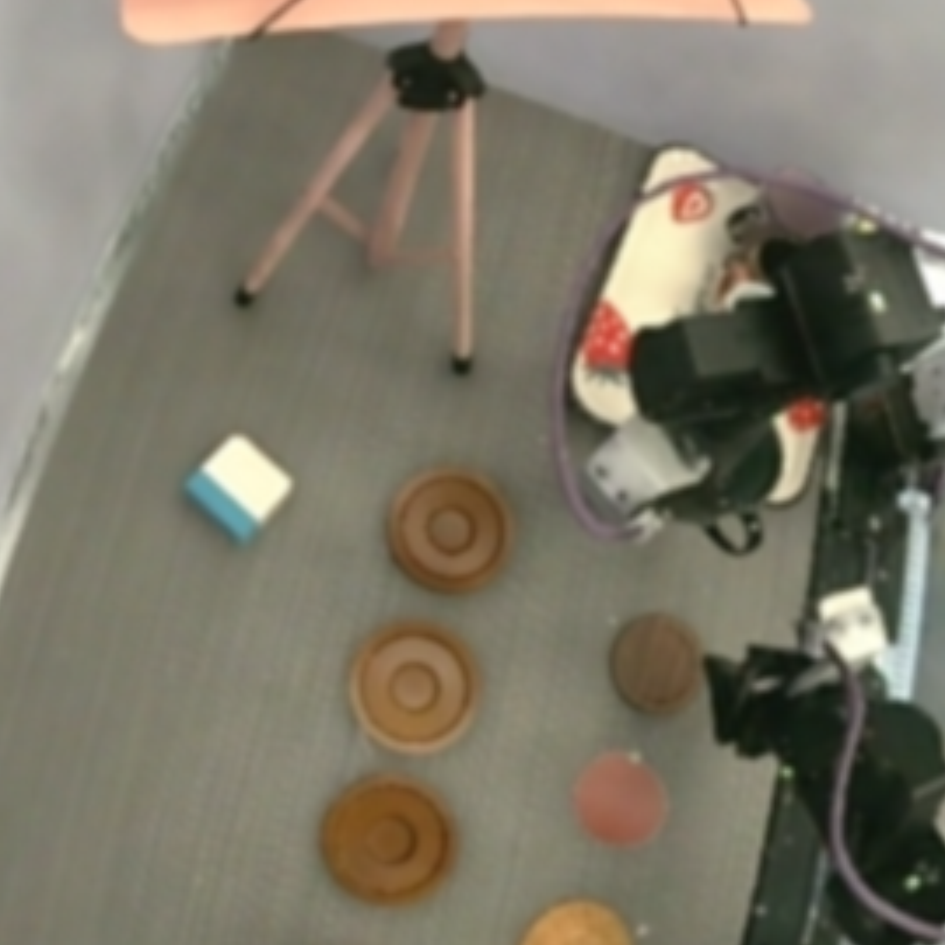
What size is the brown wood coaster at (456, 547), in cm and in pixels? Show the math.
True size ≈ 11.1 cm
Edges: (449, 465), (449, 595)
Size in the image = 595 - 465 = 130 px
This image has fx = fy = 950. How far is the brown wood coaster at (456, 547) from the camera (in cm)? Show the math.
Distance from the camera = focal length · true size / size in the image = 950 · 11.1 / 130 = 81.1 cm
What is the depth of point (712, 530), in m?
0.764
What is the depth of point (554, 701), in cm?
79.5
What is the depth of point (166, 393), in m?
0.782
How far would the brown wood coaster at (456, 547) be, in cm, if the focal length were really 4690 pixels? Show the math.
Distance from the camera = focal length · true size / size in the image = 4690 · 11.1 / 130 = 400.5 cm
